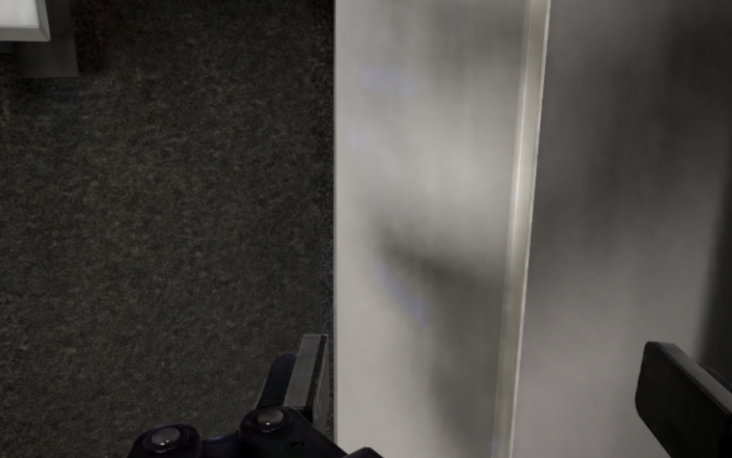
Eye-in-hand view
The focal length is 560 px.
the spot at pixel (x=695, y=200) depth estimate (inches)	16
distance from camera to the spot at pixel (x=676, y=244) (inches)	16
the spot at pixel (x=323, y=92) depth from viewpoint (inches)	40
distance from camera to the spot at pixel (x=301, y=203) (inches)	41
range to the spot at pixel (x=246, y=390) (inches)	43
the spot at pixel (x=301, y=203)–the spot at pixel (x=279, y=140) distance (inches)	5
range to the spot at pixel (x=187, y=414) (inches)	41
lens-to-spot at pixel (x=279, y=140) distance (inches)	39
